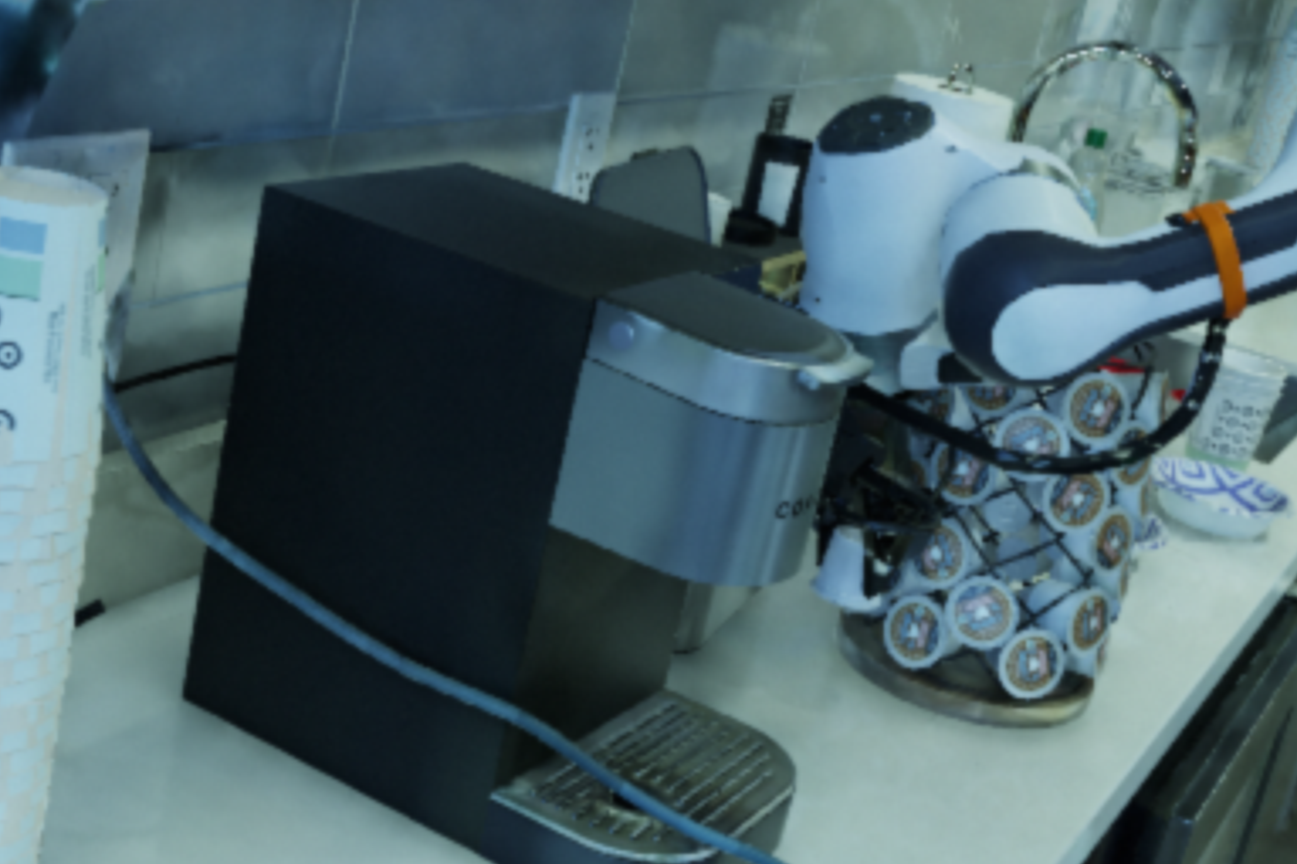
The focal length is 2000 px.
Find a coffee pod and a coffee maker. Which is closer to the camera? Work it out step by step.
Coffee pod: at (1034, 659), depth ≈ 140.7 cm
Coffee maker: at (482, 509), depth ≈ 108.7 cm
Compare the depths: 108.7 < 140.7
Closer: coffee maker
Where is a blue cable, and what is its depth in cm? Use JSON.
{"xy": [692, 828], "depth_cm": 109.2}
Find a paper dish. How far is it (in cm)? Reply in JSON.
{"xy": [1241, 499], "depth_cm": 202.6}
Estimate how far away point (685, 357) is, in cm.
101.2
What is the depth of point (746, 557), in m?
1.03
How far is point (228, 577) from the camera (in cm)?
118.6
